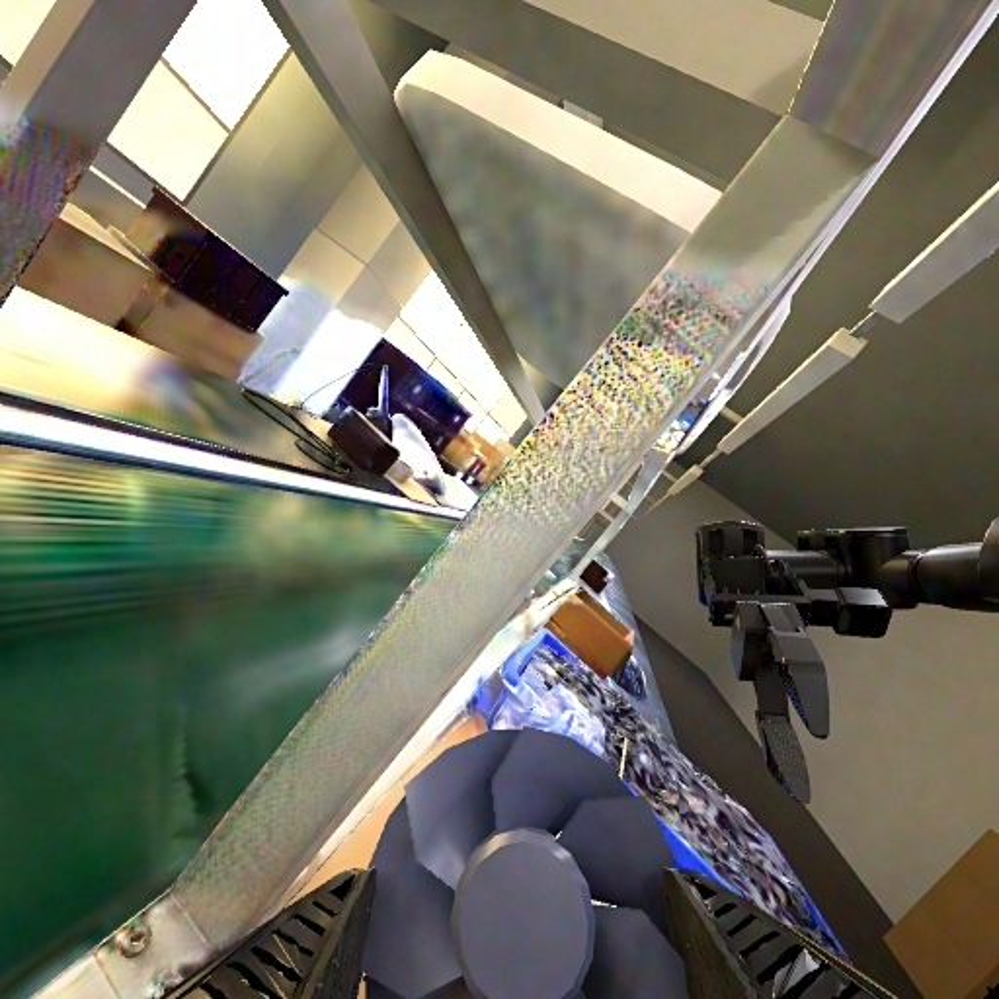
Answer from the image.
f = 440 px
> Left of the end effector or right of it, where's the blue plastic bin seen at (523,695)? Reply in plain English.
From the hand's current position, the blue plastic bin seen at (523,695) is to the right.
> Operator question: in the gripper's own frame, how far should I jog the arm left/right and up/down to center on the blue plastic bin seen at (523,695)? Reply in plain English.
The alignment correction needed for the blue plastic bin seen at (523,695) in the gripper's frame is 2.3 cm to the right and 16.8 cm down.
